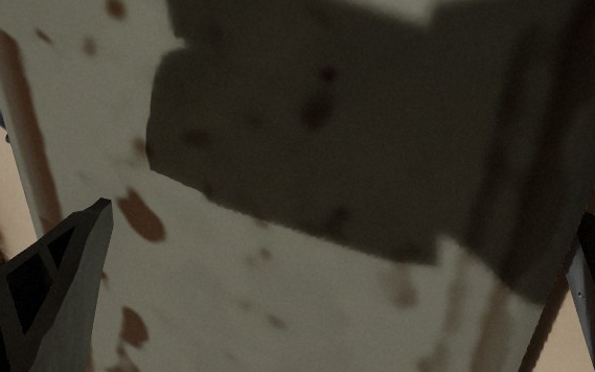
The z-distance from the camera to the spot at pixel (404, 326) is 13.8 cm.
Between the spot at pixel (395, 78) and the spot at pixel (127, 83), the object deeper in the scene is the spot at pixel (127, 83).
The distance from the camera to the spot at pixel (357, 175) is 12.0 cm.
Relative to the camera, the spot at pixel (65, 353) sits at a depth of 11.2 cm.
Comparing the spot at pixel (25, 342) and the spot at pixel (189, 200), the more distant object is the spot at pixel (189, 200).
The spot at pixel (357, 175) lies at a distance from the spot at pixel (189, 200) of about 3.3 cm.
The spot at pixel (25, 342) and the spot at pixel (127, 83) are 4.3 cm apart.
